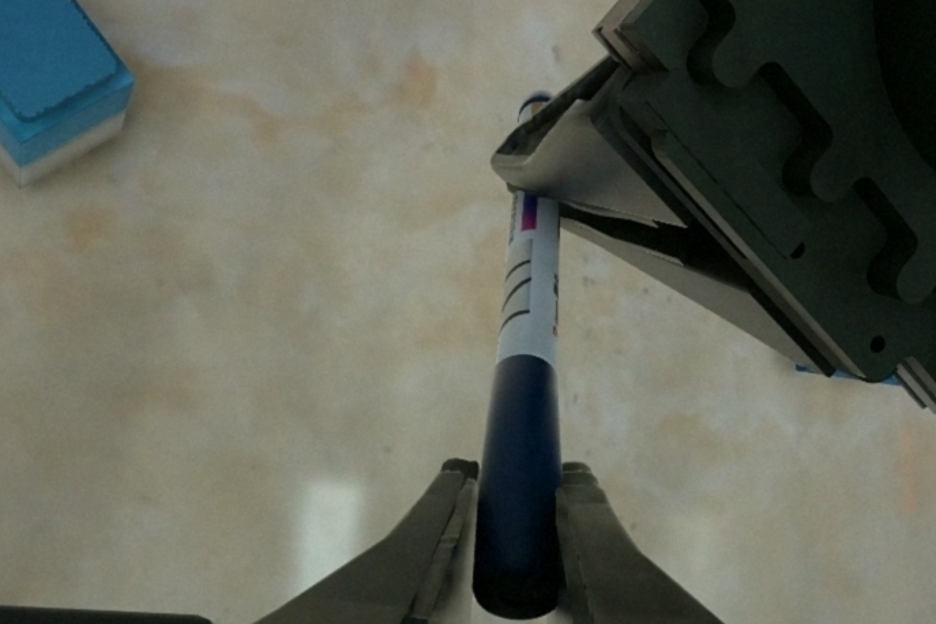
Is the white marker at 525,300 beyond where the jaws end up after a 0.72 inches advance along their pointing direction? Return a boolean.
True

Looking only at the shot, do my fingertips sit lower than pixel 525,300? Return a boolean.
True

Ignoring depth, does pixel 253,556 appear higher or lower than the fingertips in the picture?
Lower

